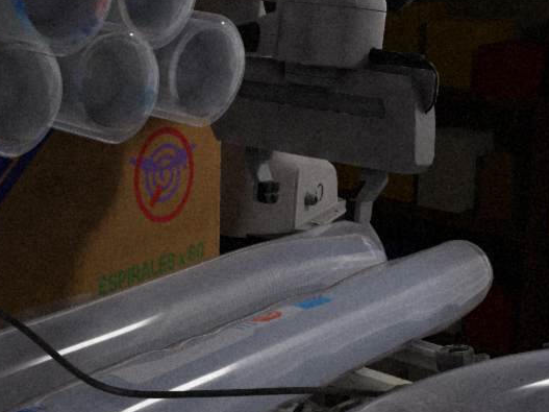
**Question:** Guess how far the cable near (145, 395) is from the lens.
A) 50.0 inches
B) 79.5 inches
C) 31.4 inches
**Answer:** C) 31.4 inches

**Question:** Guess how far the surface at (274, 223) is from the lens.
A) 97.9 inches
B) 56.2 inches
**Answer:** B) 56.2 inches

**Question:** Guess how far the surface at (99, 146) is from the lens.
A) 86.2 inches
B) 18.2 inches
C) 187.7 inches
D) 39.6 inches
**Answer:** D) 39.6 inches

**Question:** Guess how far the surface at (292, 18) is from the lens.
A) 36.2 inches
B) 75.9 inches
C) 159.2 inches
**Answer:** A) 36.2 inches

**Question:** Guess how far the surface at (149, 150) is from the lens.
A) 41.6 inches
B) 27.3 inches
**Answer:** A) 41.6 inches

**Question:** Guess how far the surface at (308, 95) is from the lens.
A) 18.1 inches
B) 37.4 inches
**Answer:** B) 37.4 inches

